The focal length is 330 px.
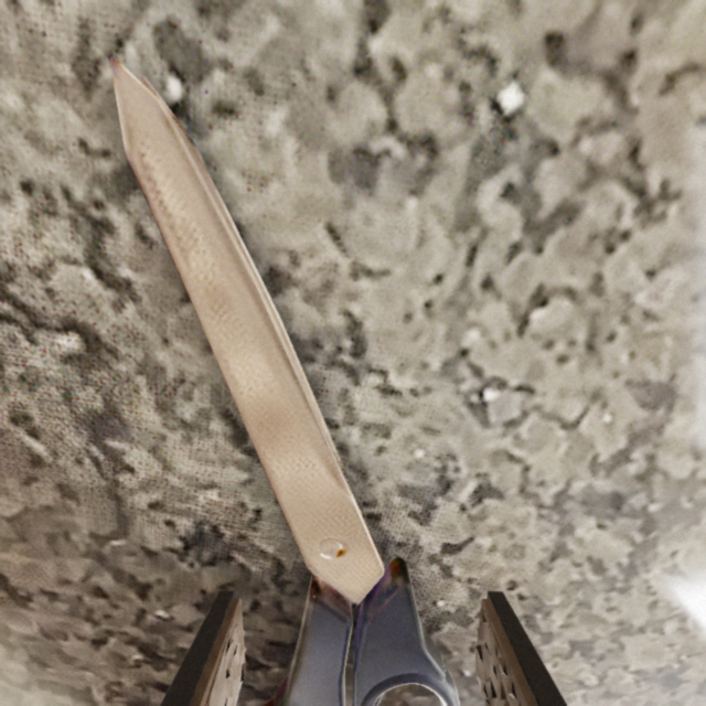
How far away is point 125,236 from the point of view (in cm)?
7.1

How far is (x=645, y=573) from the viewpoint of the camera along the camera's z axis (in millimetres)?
103

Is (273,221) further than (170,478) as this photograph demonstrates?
No

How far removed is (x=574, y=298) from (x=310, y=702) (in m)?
0.132

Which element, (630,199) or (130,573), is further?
(130,573)

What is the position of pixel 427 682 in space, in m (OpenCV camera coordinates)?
(0.022, 0.095, 0.097)

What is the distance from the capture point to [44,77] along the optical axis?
62mm

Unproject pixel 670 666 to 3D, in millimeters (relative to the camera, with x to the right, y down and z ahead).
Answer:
(111, 110, 117)

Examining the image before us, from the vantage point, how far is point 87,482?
0.299ft

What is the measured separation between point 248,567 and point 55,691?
9.6cm

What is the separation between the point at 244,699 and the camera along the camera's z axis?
0.122 metres

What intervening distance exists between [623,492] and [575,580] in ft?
0.112

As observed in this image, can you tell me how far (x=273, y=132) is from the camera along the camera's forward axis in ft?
0.214

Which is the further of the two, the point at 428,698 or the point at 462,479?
the point at 428,698

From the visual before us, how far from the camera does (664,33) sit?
6.1 centimetres

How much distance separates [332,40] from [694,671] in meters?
0.217

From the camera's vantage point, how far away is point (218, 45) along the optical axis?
0.061 m
